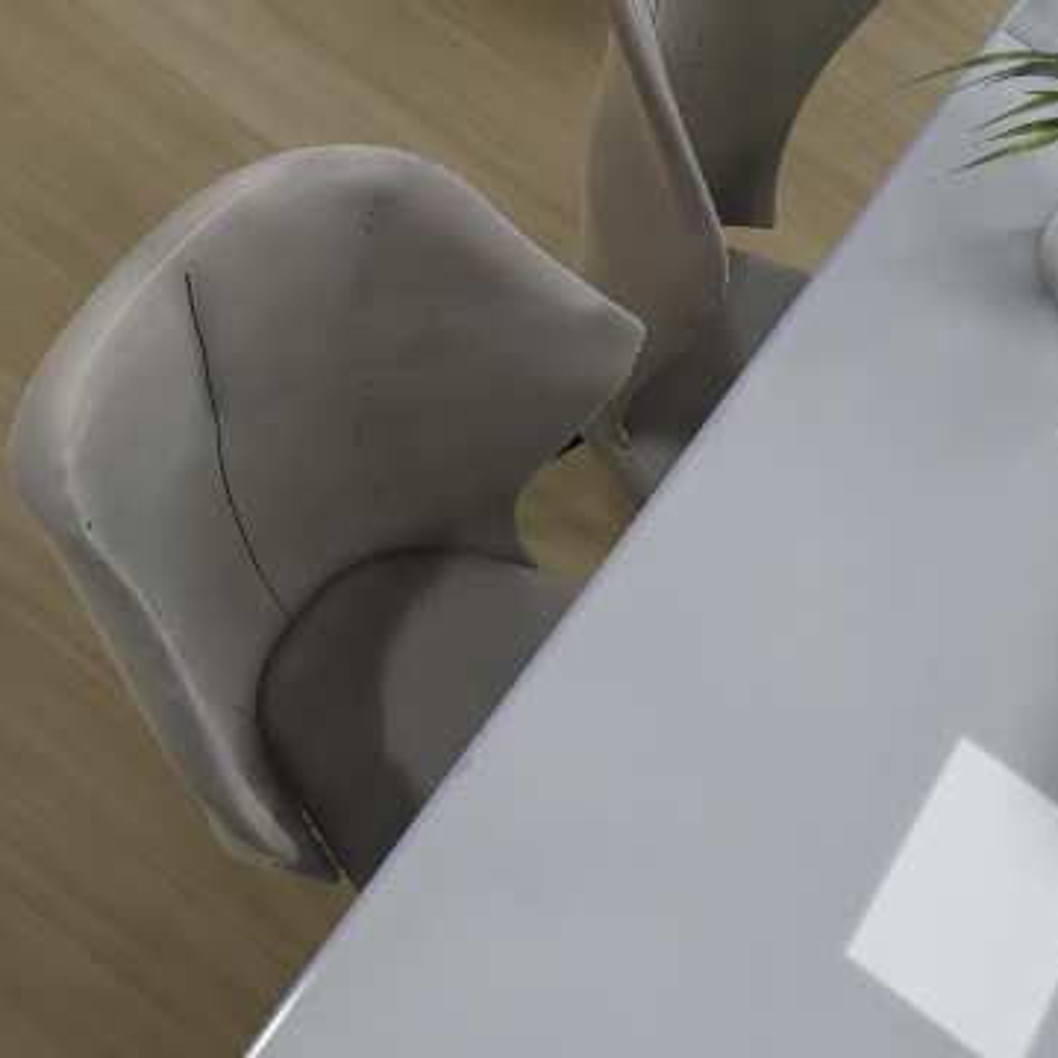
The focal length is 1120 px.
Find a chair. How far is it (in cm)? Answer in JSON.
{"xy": [198, 427], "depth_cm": 66.7}
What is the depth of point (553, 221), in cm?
171.2
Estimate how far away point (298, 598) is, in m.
0.984
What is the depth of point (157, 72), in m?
1.674
